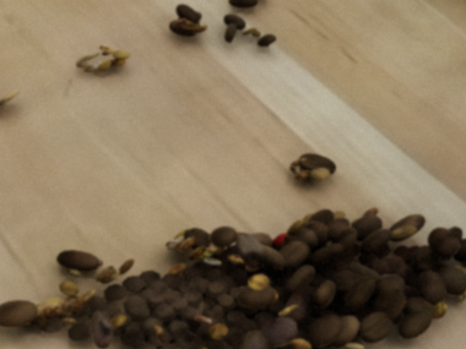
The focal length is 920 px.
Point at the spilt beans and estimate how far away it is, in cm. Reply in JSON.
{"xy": [357, 276], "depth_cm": 24.7}
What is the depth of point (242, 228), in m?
0.28
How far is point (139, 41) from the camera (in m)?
0.35
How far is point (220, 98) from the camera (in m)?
0.33
